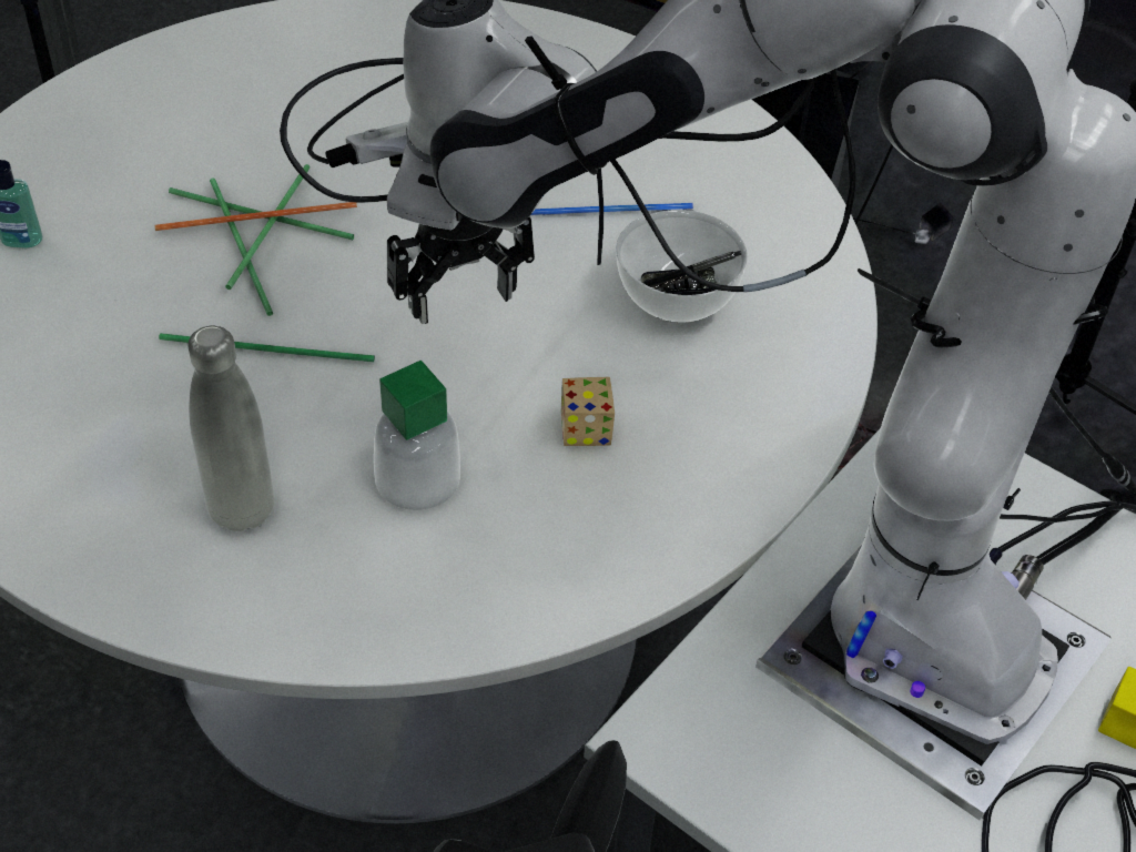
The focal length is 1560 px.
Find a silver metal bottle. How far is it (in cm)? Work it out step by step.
Position in the image: (227, 480)
Edges: (195, 454), (265, 442)
Apparent size = √((265 − 195)² + (454 − 442)²) = 71 px
Real size ≈ 6.8 cm
Depth = focal length × real size ÷ apparent size = 1560 × 6.8 ÷ 71 = 149.4 cm
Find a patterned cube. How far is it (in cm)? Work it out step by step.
Position in the image: (594, 418)
Edges: (587, 377), (587, 445)
Apparent size = 445 − 377 = 68 px
Real size ≈ 7.5 cm
Depth = focal length × real size ÷ apparent size = 1560 × 7.5 ÷ 68 = 172.1 cm
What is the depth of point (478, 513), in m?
1.650
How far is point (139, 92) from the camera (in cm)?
211.8
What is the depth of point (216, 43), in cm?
220.0
